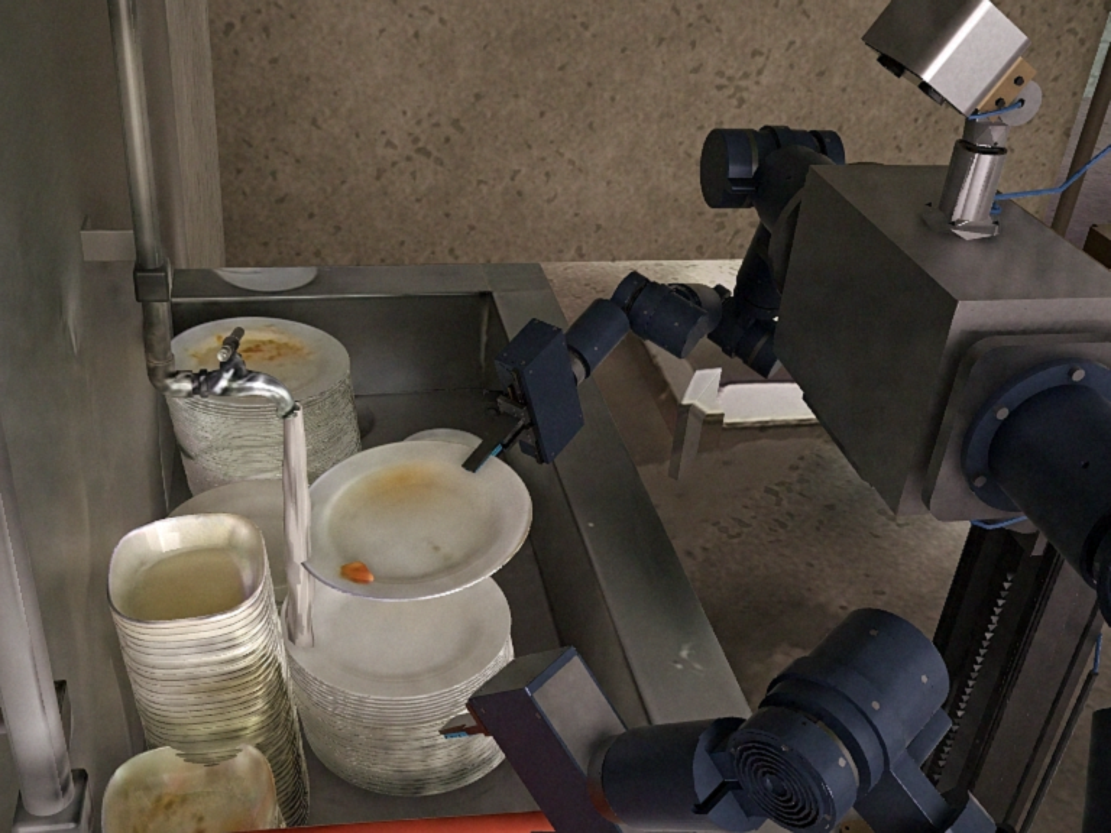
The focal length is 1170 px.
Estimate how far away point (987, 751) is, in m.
1.325
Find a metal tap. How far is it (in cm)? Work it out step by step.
Location: (236, 379)
Endpoints: (200, 368), (290, 393)
Apparent span = √((290 - 200)² + (393 - 368)²) = 93 px
Physical span ≈ 8.3 cm
Depth = focal length × physical span / apparent span = 1170 × 8.3 / 93 = 104.4 cm
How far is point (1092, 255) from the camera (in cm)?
107.6
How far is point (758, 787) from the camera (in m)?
0.572
